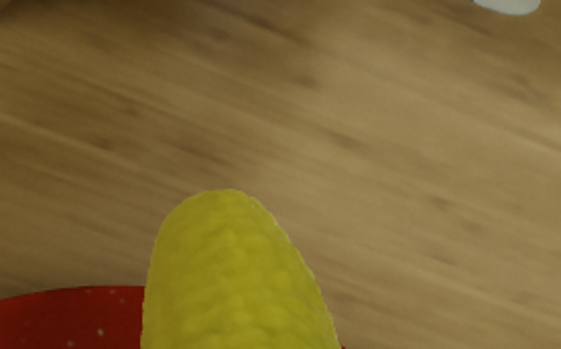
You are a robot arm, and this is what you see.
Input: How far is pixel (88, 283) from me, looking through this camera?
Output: roughly 32.1 cm
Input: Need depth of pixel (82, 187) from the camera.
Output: roughly 34.8 cm
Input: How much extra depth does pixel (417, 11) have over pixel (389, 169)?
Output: roughly 10.2 cm
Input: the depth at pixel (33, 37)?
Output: roughly 39.1 cm
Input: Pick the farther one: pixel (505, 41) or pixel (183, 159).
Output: pixel (505, 41)
